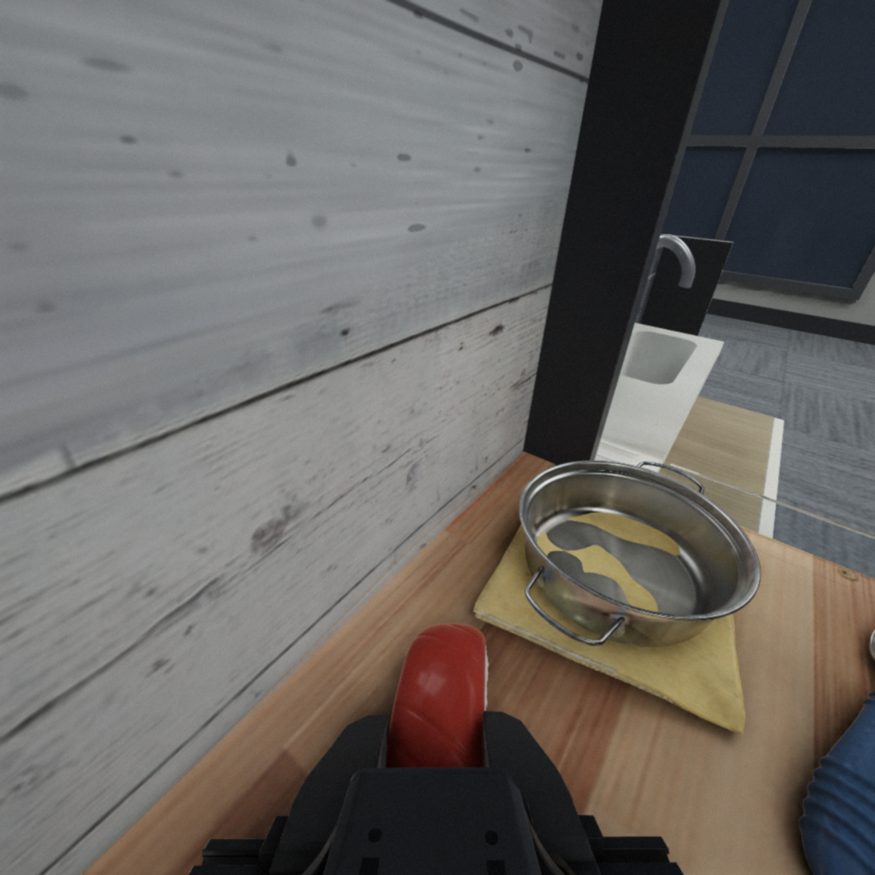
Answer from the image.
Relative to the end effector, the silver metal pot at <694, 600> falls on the right.
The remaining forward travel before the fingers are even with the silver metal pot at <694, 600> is 6.0 cm.
